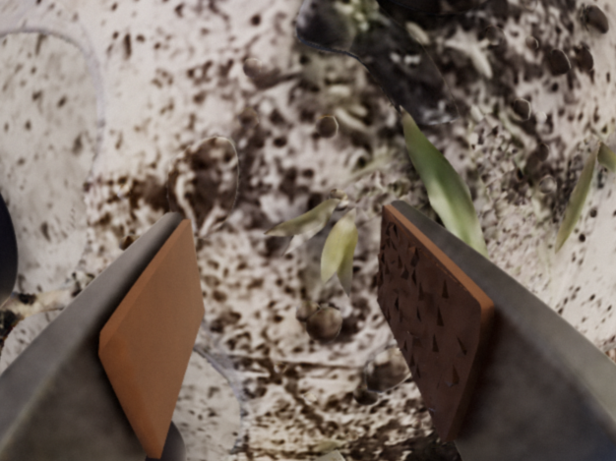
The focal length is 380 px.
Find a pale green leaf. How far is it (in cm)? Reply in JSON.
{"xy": [343, 252], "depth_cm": 13.1}
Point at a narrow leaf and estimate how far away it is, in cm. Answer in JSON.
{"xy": [606, 154], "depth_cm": 11.4}
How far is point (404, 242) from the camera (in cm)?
6.9
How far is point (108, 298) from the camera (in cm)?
4.6
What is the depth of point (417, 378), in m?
0.061
